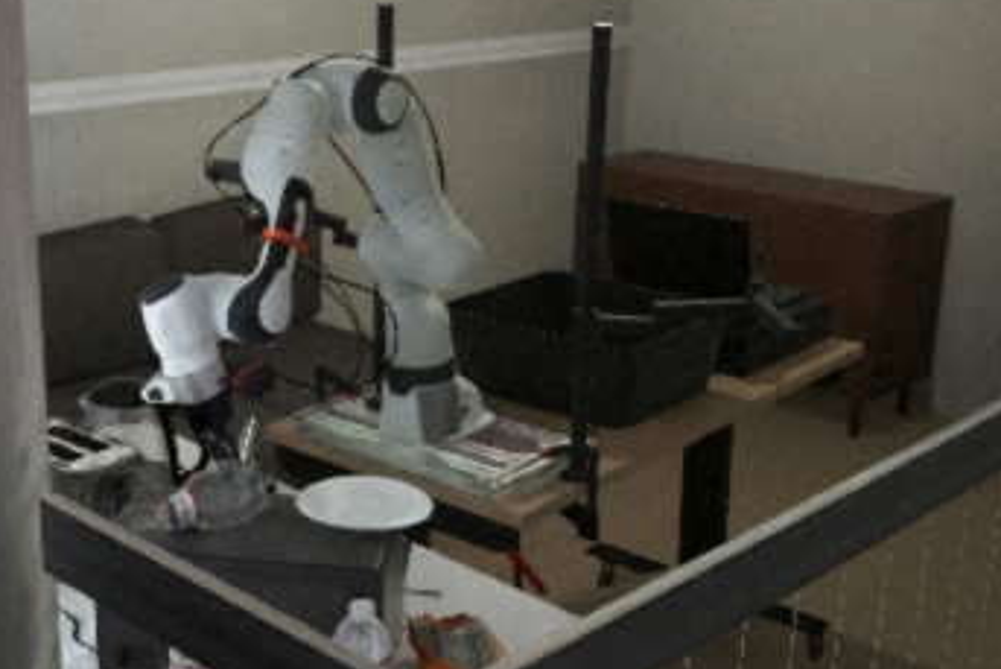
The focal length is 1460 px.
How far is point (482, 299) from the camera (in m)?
3.004
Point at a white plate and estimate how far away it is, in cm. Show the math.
Position in the image: (366, 506)
Opposite edges: (297, 503), (431, 503)
Span in the image = 431 - 297 = 134 px
Actual span ≈ 17.0 cm
Distance = focal length · actual span / span in the image = 1460 · 17.0 / 134 = 185.2 cm
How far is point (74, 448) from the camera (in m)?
2.139
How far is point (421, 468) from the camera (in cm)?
250.0
